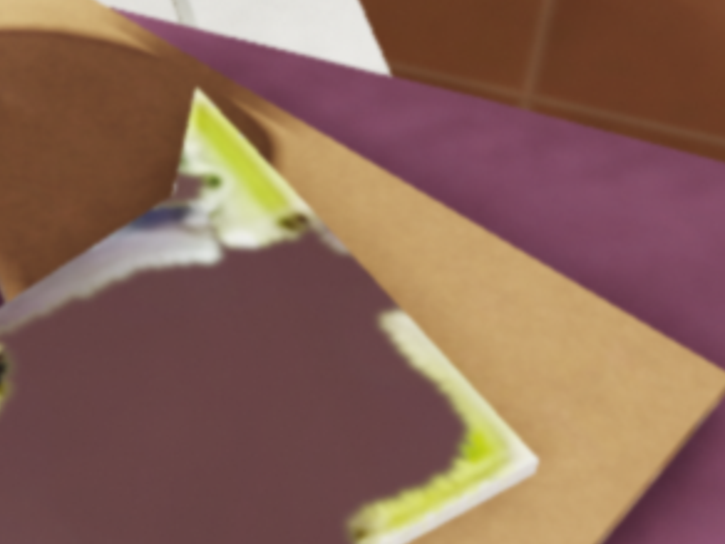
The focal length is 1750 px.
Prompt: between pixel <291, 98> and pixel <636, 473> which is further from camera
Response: Pixel <291, 98>.

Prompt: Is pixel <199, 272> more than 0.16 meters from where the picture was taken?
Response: Yes.

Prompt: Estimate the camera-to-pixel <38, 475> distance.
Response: 0.188 meters.

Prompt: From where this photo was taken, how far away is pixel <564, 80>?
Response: 1.476 meters.

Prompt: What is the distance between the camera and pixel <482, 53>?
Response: 1.488 meters.

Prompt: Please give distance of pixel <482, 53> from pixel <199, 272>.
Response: 1.295 meters.

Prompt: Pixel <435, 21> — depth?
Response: 1.512 meters.

